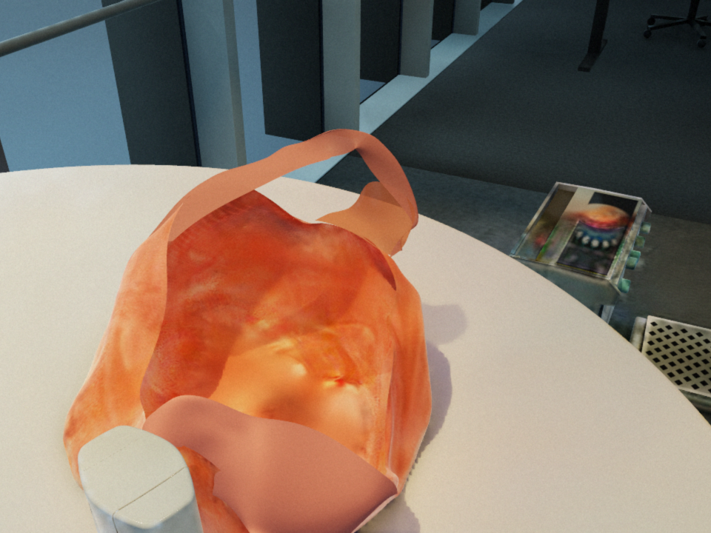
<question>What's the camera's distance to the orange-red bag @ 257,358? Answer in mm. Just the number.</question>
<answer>450</answer>
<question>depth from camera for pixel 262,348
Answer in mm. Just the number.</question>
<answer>459</answer>
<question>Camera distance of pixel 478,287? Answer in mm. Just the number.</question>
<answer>515</answer>
